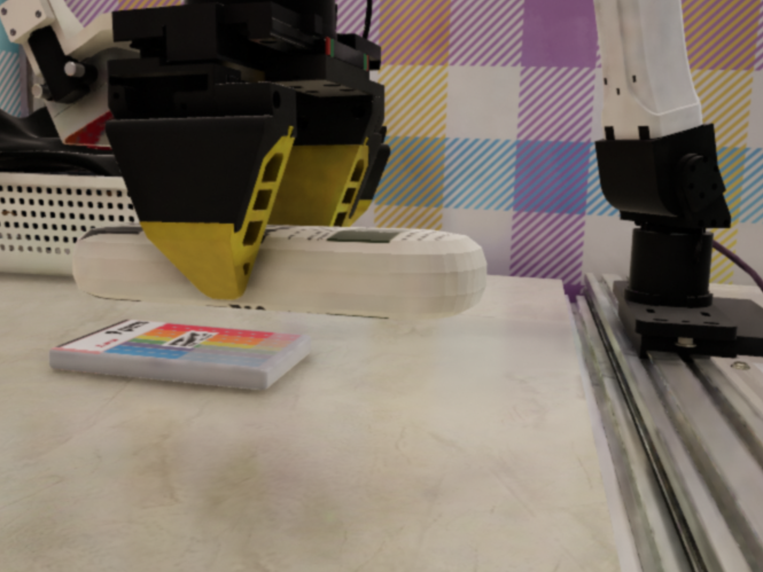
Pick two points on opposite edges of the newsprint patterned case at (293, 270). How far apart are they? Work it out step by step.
Real span ≈ 15.9 cm
Edge pixels: (72, 264), (486, 276)
Span in the image = √((486 - 72)² + (276 - 264)²) = 414 px
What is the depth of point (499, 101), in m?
1.001
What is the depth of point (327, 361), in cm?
54.2
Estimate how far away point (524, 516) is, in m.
0.319
